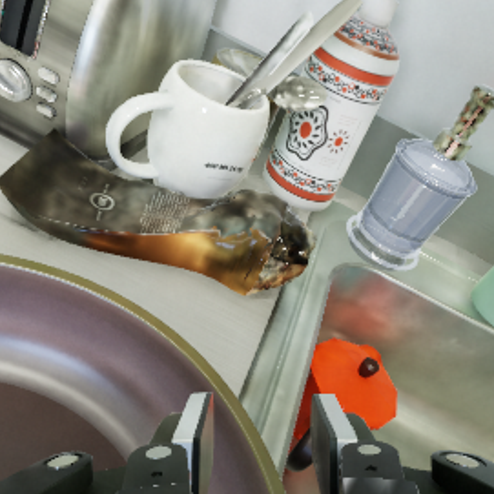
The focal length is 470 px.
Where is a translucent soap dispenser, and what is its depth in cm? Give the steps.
Location: (418, 174)
Edge pixels: (395, 147), (462, 202)
Apparent size = sqrt((462 - 395)**2 + (202 - 147)**2) = 87 px
Real size ~ 8.1 cm
Distance from the camera = focal length * real size / apparent size = 470 * 8.1 / 87 = 43.8 cm
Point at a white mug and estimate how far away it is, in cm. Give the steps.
Location: (208, 159)
Edge pixels: (129, 100), (256, 154)
Apparent size = sqrt((256 - 129)**2 + (154 - 100)**2) = 138 px
Real size ~ 11.6 cm
Distance from the camera = focal length * real size / apparent size = 470 * 11.6 / 138 = 39.5 cm
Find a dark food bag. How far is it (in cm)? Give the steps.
Location: (254, 225)
Edge pixels: (7, 169), (307, 259)
Apparent size = sqrt((307 - 7)**2 + (259 - 169)**2) = 313 px
Real size ~ 23.7 cm
Distance from the camera = focal length * real size / apparent size = 470 * 23.7 / 313 = 35.6 cm
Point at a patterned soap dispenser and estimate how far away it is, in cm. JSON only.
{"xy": [298, 175], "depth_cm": 50.5}
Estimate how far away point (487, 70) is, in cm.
52.1
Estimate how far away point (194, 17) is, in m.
0.476
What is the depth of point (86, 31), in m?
0.352
